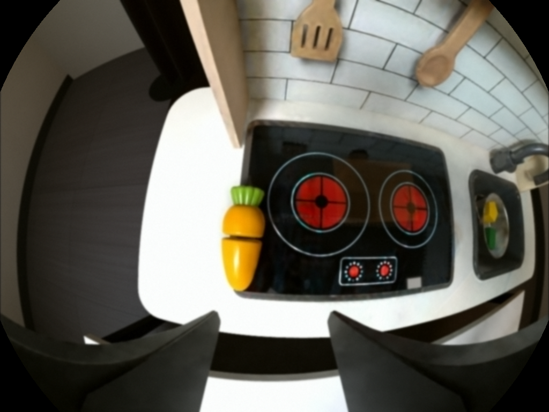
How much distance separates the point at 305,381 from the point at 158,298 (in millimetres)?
284

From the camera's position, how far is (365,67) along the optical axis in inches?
6.41

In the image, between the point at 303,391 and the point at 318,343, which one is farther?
the point at 318,343

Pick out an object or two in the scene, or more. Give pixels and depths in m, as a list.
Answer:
- wooden slotted spatula (326, 17): 0.099 m
- wooden spoon (435, 64): 0.113 m
- toy carrot (250, 219): 0.162 m

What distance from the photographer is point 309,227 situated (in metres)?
0.198

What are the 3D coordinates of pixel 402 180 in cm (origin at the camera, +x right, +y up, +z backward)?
(15.2, 3.0, -20.9)

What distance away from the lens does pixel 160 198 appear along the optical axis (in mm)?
207

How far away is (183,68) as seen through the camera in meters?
0.806

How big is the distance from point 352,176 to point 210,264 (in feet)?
0.573

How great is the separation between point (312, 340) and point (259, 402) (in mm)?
488

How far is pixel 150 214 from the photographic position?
20.3 centimetres

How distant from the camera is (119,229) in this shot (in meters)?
0.750

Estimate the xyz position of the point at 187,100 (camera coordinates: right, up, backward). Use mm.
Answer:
(-117, 142, -233)

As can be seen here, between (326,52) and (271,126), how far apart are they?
0.347 ft

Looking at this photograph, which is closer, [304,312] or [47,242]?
[304,312]

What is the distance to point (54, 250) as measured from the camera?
712mm

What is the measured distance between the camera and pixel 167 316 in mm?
181

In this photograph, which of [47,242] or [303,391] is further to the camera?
[47,242]
